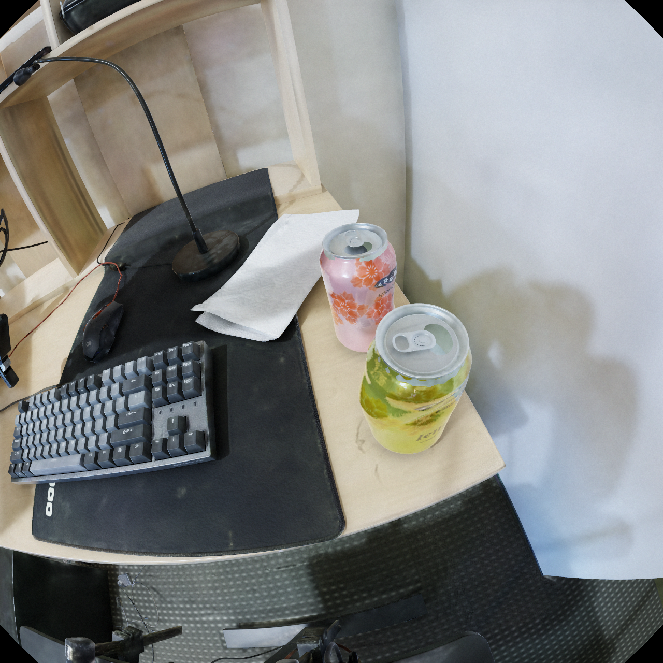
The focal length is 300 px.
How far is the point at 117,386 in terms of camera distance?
27.8cm

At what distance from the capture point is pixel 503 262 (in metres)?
0.594

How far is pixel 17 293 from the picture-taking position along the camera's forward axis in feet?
1.969

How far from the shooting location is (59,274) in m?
0.577

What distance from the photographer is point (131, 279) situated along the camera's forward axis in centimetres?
48.5

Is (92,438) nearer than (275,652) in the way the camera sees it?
Yes

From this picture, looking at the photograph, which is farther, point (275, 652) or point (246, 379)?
point (275, 652)

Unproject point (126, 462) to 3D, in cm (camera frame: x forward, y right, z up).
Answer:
(23.4, -20.2, -12.9)

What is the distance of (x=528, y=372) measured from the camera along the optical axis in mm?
608

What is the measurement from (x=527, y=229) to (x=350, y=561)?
39.39 inches

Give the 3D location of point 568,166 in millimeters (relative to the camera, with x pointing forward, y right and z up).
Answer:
(331, 379, 264)

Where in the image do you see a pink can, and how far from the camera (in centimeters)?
[364,284], 23.6 centimeters

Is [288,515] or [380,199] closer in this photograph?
[288,515]

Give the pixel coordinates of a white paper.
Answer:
(289,244)

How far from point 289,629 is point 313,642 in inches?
26.07

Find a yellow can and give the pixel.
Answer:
(420,335)

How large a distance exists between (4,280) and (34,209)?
0.643 m

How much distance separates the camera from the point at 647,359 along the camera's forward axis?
0.925 ft

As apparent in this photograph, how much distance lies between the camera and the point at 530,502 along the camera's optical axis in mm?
657

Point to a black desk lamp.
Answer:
[225,250]

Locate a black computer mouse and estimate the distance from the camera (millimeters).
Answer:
[105, 323], 367 millimeters

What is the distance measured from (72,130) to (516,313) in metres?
1.225
